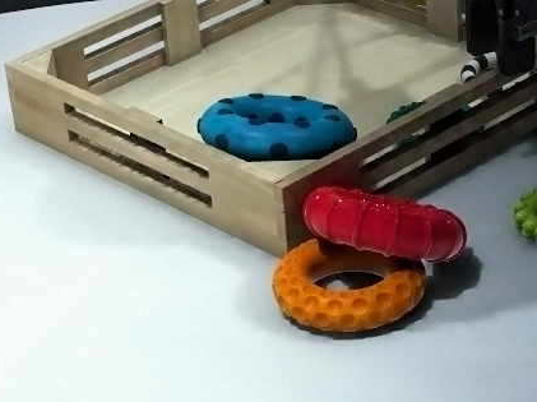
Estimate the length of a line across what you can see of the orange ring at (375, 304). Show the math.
True size: about 8.6 cm
Edge pixels: (274, 273), (417, 304)
Size in the image = sqrt((417 - 274)^2 + (304 - 273)^2) = 146 px
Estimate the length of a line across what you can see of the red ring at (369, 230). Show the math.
True size: about 9.5 cm
Edge pixels: (303, 208), (466, 241)
Size in the image = sqrt((466 - 303)^2 + (241 - 208)^2) = 166 px
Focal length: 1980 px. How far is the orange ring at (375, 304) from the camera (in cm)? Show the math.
Distance from the camera = focal length * true size / size in the image = 1980 * 8.6 / 146 = 116.6 cm
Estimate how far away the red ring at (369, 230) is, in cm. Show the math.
Distance from the camera = focal length * true size / size in the image = 1980 * 9.5 / 166 = 113.3 cm
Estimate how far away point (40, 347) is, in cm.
114.6
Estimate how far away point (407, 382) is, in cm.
107.3
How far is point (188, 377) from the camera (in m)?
1.102
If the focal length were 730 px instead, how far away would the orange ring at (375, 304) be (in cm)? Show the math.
Distance from the camera = focal length * true size / size in the image = 730 * 8.6 / 146 = 43.0 cm
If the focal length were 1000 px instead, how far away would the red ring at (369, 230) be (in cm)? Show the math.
Distance from the camera = focal length * true size / size in the image = 1000 * 9.5 / 166 = 57.2 cm
